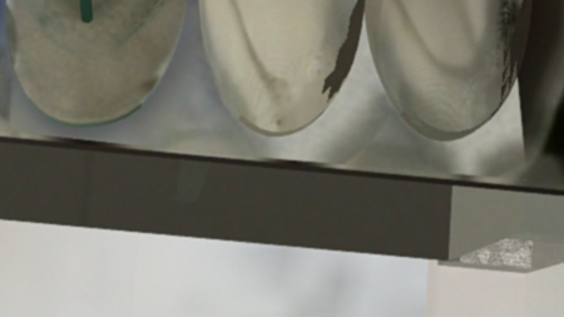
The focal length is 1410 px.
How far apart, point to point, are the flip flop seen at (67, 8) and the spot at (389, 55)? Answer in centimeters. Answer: 19.4 centimeters
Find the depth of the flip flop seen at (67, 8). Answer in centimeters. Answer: 83.6 centimeters
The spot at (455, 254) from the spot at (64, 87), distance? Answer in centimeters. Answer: 54.5 centimeters
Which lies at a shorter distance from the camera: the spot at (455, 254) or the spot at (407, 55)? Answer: the spot at (407, 55)
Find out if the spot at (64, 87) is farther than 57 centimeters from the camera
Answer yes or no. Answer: yes
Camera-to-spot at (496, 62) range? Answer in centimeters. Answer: 82.7 centimeters
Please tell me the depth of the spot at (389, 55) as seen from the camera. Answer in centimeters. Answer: 83.8 centimeters
